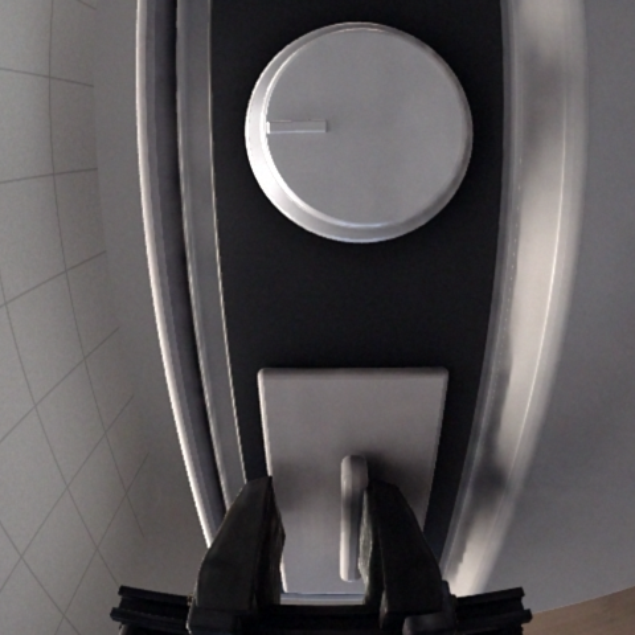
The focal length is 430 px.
the surface at (x=204, y=392) fingertip range = 4.8 cm.
the surface at (x=187, y=105) fingertip range = 11.5 cm.
